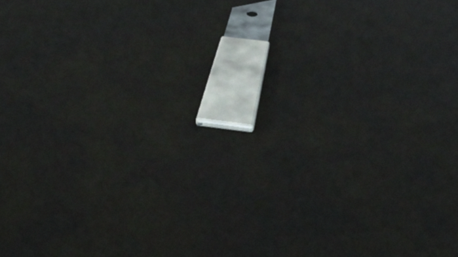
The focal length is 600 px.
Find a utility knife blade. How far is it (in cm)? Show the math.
Location: (240, 59)
Endpoints: (214, 58), (265, 67)
Size in pixels = sqrt((265 - 214)^2 + (67 - 58)^2) = 52 px
Real size: about 2.0 cm
Distance = focal length * real size / size in pixels = 600 * 2.0 / 52 = 23.1 cm
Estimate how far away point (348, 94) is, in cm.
21.7
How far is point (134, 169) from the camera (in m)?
0.183
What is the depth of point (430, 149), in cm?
19.6
